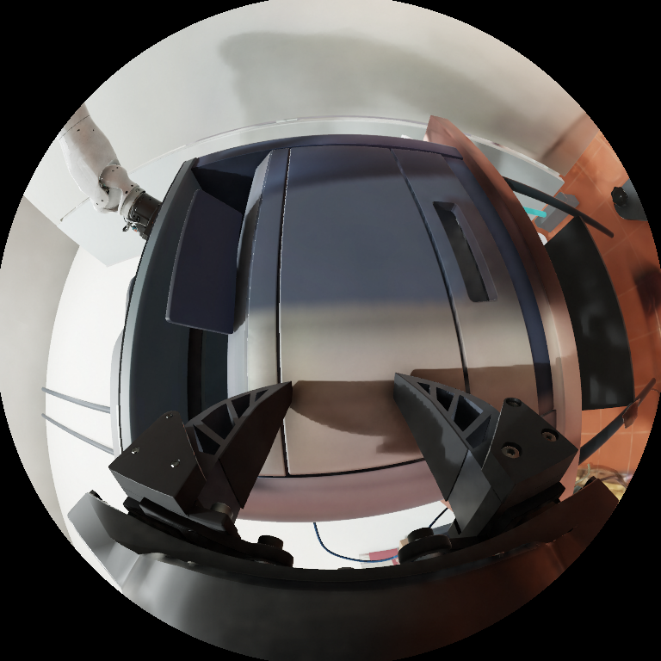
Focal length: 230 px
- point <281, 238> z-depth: 15 cm
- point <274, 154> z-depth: 19 cm
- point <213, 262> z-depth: 15 cm
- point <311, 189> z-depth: 17 cm
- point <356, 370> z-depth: 12 cm
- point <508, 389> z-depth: 12 cm
